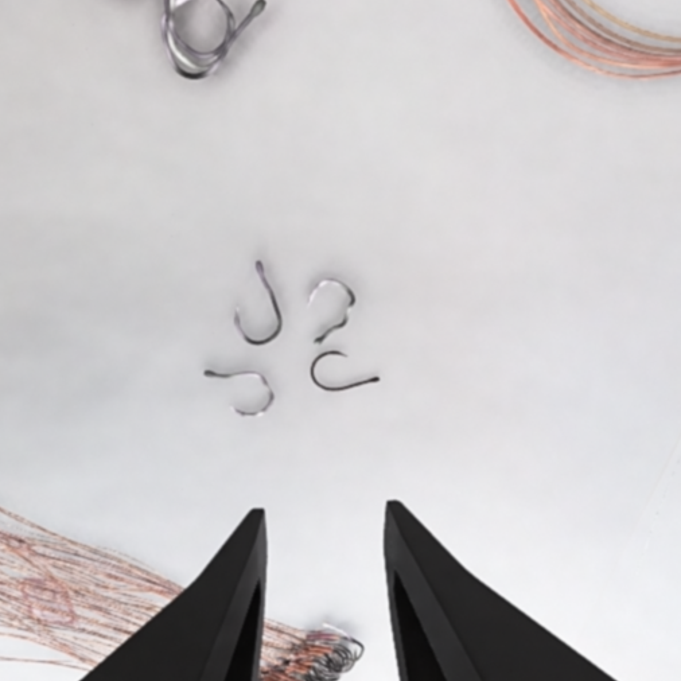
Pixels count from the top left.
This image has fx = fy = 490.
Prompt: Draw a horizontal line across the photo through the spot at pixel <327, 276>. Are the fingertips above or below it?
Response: In the photo, the fingertips are below the spot at pixel <327, 276>.

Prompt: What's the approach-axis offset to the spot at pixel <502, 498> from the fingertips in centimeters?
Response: About 10.2 centimeters, forward only.

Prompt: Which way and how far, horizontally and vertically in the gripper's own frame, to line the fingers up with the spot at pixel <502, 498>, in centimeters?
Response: Move 9.1 centimeters to the right and 8.1 centimeters down.

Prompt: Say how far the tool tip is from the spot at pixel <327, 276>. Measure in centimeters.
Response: 10.6 centimeters.

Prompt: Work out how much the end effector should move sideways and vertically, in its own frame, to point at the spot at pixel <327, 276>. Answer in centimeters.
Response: To center the spot at pixel <327, 276> on the tool axis, the gripper moves 0.3 centimeters to the right and 3.0 centimeters up.

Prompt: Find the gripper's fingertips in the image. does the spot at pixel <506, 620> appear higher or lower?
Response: The spot at pixel <506, 620> is lower in the image.

